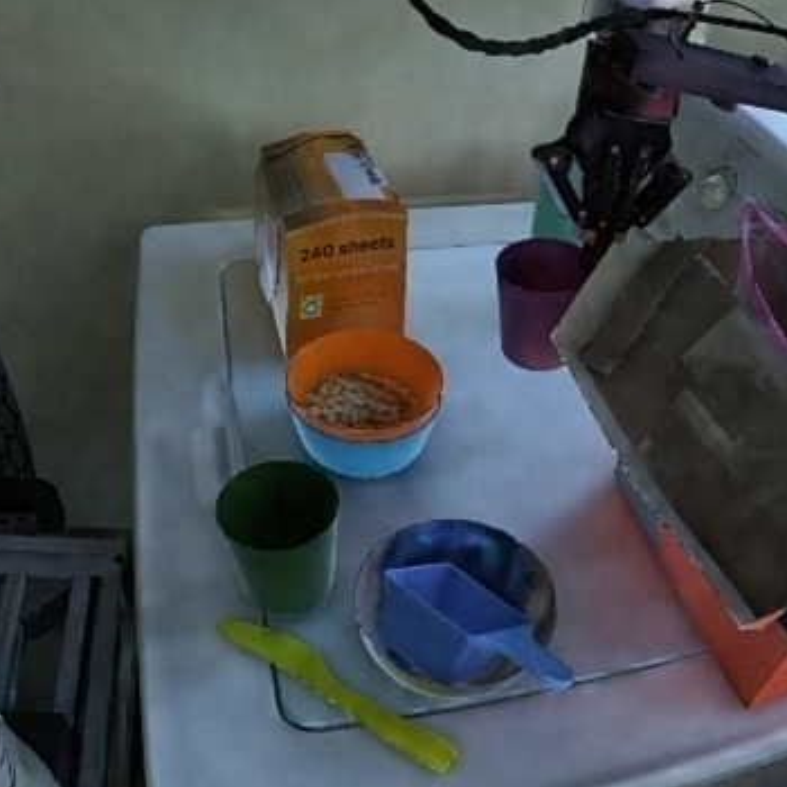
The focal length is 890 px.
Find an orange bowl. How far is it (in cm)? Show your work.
Pixel: (306, 365)
Endpoints: (286, 384), (442, 384)
Span in the image = 442 − 286 = 156 px
True span ≈ 11.9 cm
Distance from the camera = focal length × true span ÷ span in the image = 890 × 11.9 ÷ 156 = 67.9 cm
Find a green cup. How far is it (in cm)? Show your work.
Pixel: (291, 504)
Endpoints: (224, 538), (335, 538)
Span in the image = 335 − 224 = 111 px
True span ≈ 6.7 cm
Distance from the camera = focal length × true span ÷ span in the image = 890 × 6.7 ÷ 111 = 53.7 cm
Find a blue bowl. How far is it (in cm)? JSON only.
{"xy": [356, 453], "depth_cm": 62.9}
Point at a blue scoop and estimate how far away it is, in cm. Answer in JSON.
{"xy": [441, 635], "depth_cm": 47.5}
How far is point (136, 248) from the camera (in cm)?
103.2
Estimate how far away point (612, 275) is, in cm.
55.9
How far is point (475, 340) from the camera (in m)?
0.807
